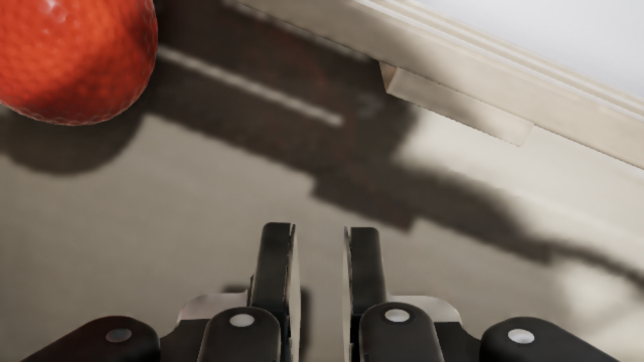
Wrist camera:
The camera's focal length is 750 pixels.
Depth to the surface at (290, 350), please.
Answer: 132 millimetres
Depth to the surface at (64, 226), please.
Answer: 214 millimetres
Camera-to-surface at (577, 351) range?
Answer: 112 millimetres
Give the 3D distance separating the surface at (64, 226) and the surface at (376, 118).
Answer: 94 millimetres
